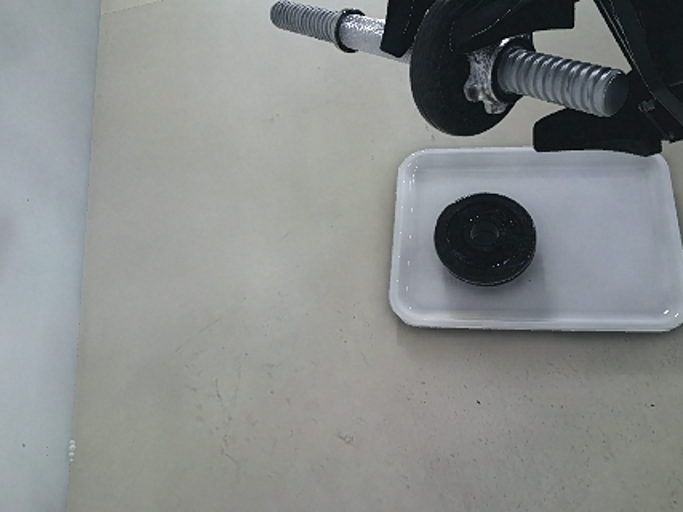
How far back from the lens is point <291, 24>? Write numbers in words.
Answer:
Fifty-six centimetres
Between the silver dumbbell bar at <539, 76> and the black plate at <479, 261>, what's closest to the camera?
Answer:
The silver dumbbell bar
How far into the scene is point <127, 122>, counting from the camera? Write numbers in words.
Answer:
Eighty centimetres
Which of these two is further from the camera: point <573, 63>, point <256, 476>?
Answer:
Point <256, 476>
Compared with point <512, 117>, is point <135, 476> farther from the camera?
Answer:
No
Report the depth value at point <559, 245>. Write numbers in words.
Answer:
Sixty-one centimetres
